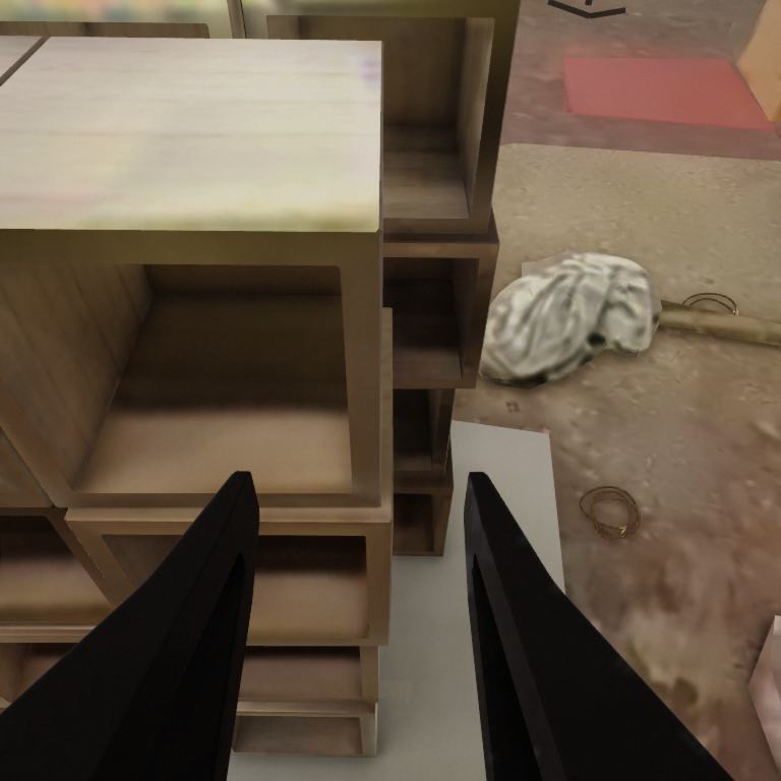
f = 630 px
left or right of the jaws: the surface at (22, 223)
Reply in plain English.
Left.
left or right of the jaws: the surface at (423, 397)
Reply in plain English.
Right.
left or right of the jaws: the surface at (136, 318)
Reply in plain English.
Left.
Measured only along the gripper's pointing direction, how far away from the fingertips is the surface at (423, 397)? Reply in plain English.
226 millimeters more.
